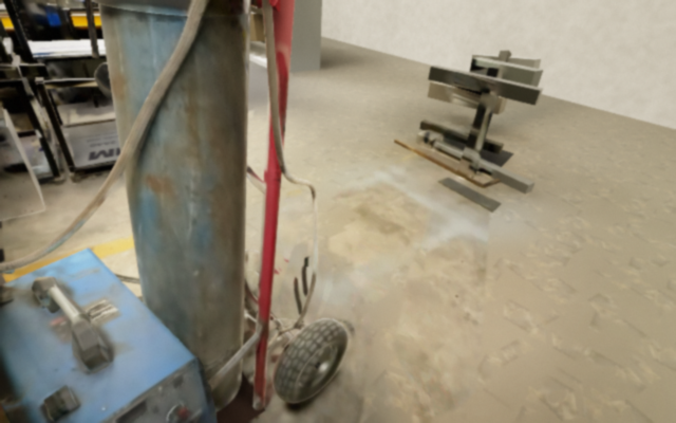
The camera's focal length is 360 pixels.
Q: For the log: distance between the grey metal handle at (47, 291) and the thin beige-grey hose at (271, 72)?
A) 0.597 m
B) 0.346 m
A: A) 0.597 m
Q: Determine whether the surface at (196, 56) is positioned at a distance of less than 0.9 m from the camera.
A) Yes
B) No
A: A) Yes
Q: Depth estimate for the thin beige-grey hose at (271, 72), please.
A) 1.698 m
B) 0.927 m
C) 3.112 m
D) 0.506 m
A: D) 0.506 m
Q: Find the real distance, not the image one, between the surface at (139, 14) and the surface at (332, 274).
A) 0.563 m
B) 1.150 m
C) 2.350 m
A: B) 1.150 m
Q: Q: distance between the surface at (167, 403) and the surface at (293, 316)?
A) 0.376 m
B) 1.290 m
C) 0.696 m
D) 0.203 m
A: C) 0.696 m
